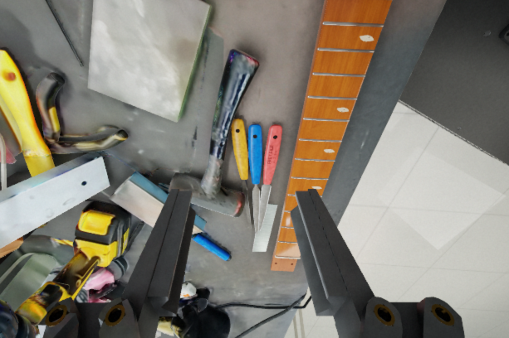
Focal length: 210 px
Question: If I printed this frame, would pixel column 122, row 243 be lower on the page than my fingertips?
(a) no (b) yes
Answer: b

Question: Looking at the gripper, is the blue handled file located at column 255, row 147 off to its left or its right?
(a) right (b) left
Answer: a

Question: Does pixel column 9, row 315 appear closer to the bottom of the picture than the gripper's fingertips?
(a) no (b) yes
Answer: b

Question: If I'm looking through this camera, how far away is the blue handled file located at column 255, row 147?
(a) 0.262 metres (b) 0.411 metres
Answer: a

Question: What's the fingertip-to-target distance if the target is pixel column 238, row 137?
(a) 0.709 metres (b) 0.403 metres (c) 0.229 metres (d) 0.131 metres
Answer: d

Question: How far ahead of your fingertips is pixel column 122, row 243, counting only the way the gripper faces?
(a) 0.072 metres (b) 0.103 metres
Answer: b

